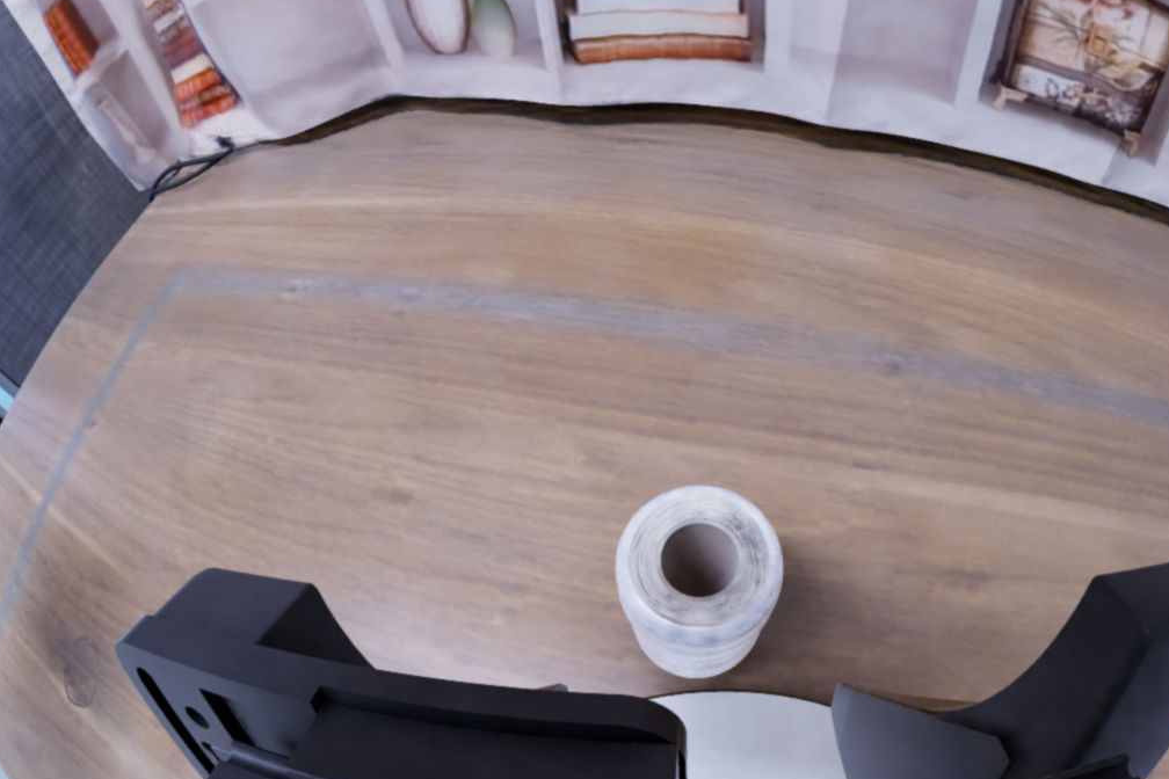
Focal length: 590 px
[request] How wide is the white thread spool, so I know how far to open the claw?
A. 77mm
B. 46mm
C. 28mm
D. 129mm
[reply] B.
